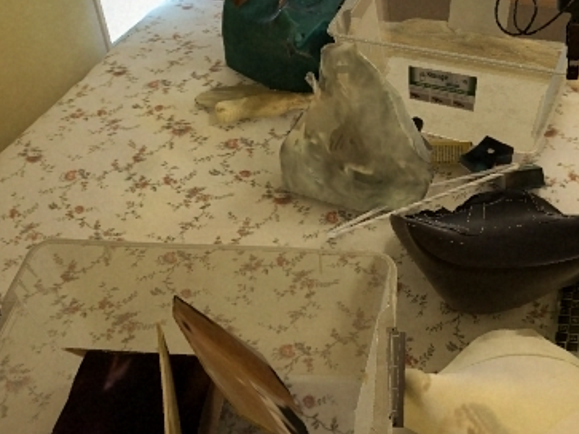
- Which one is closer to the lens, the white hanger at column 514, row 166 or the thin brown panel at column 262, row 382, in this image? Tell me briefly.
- The thin brown panel, it seems.
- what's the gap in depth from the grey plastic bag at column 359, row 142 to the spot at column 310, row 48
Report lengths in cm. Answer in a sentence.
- I'd say 23 cm.
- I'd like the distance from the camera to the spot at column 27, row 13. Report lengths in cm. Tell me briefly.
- Roughly 182 cm from the viewpoint.
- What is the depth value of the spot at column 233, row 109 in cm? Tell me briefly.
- About 170 cm from the camera.
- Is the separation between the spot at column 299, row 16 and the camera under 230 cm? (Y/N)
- Y.
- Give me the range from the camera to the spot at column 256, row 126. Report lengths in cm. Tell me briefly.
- About 169 cm from the camera.
